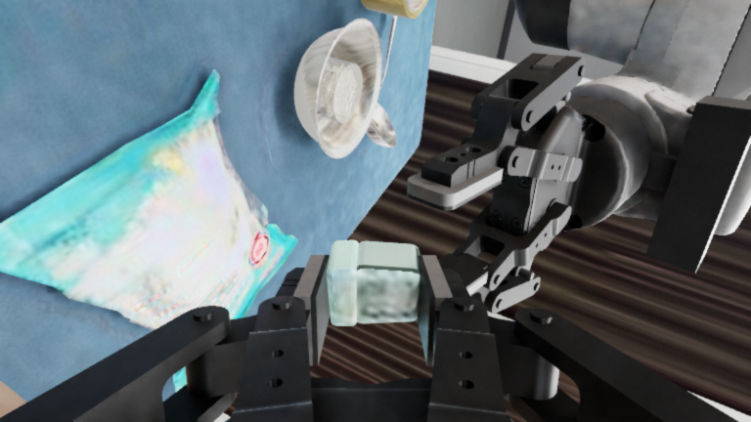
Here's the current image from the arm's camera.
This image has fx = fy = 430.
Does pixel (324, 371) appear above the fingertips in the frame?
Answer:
no
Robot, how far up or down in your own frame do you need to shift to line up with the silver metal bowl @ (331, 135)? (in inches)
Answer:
1.0 inches up
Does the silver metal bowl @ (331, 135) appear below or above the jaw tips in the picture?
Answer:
above
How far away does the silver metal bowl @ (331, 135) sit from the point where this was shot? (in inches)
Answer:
18.1 inches
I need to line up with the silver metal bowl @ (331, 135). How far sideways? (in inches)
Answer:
1.8 inches left
